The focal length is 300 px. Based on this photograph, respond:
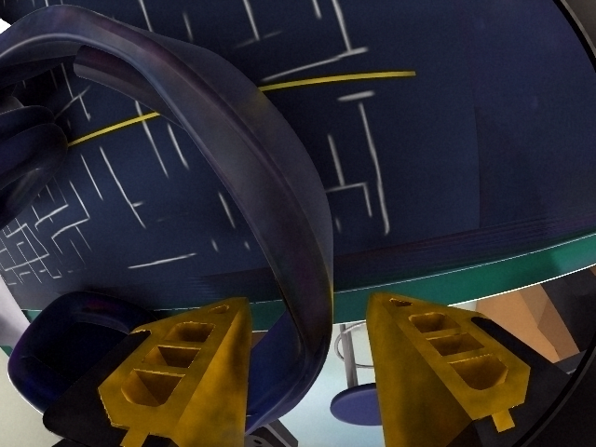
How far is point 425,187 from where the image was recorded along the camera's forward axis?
9.8cm

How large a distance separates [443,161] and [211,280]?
110 millimetres

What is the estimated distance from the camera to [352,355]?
3.568 ft

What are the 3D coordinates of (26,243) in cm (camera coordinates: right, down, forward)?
(-18.9, 1.4, 14.8)

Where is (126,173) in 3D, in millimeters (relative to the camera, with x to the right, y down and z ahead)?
(-72, -21, 110)

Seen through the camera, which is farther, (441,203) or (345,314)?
(345,314)

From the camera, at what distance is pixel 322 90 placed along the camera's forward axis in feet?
0.284

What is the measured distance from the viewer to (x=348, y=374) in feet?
2.716

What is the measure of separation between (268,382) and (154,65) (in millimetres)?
109

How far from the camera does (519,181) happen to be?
9.1cm

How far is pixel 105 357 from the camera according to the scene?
0.169 feet

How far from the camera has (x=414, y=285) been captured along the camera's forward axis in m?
0.124

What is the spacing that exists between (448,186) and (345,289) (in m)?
0.061

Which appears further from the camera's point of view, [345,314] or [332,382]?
[332,382]

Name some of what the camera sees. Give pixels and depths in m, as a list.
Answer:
- dark blue headphones (237, 118): 0.051 m
- stool (361, 406): 0.751 m

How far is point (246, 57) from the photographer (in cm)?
8.3

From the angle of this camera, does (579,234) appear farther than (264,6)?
Yes

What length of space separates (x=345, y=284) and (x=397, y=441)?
71 millimetres
